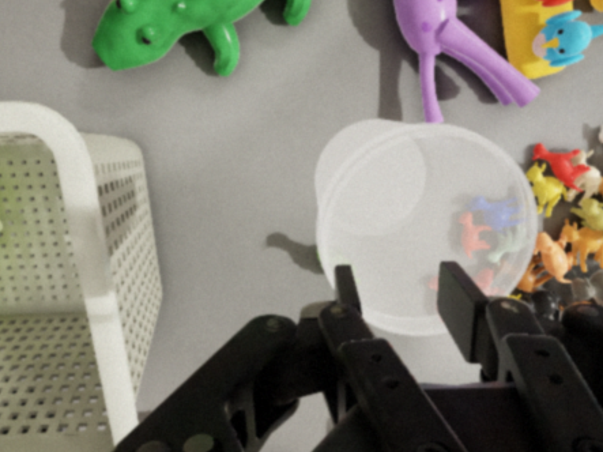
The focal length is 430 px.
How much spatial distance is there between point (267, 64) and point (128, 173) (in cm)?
11.3

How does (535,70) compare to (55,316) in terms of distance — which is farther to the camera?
(55,316)

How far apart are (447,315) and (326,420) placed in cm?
25.7

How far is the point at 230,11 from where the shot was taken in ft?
0.82

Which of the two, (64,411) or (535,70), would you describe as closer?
(64,411)

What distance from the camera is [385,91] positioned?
0.29m

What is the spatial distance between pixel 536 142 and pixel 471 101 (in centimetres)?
5.8

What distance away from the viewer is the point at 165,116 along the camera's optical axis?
295mm

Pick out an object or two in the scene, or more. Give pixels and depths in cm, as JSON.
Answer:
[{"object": "small toy animal", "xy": [566, 174], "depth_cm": 29.4}, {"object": "purple giraffe toy", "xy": [415, 4], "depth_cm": 25.1}, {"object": "green crocodile toy", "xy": [138, 38], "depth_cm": 25.1}]

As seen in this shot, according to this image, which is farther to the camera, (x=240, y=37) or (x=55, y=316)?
(x=55, y=316)

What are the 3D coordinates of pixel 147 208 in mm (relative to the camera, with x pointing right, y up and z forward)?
(-108, 12, 305)

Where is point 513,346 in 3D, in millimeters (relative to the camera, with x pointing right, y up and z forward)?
(47, -27, 95)

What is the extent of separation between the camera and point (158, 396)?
0.36 metres

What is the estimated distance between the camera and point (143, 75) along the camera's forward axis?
0.941ft

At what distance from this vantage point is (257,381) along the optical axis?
0.12 metres

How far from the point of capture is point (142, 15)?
24.6 centimetres

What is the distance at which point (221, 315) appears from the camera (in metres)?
0.34

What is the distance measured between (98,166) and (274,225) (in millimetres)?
139
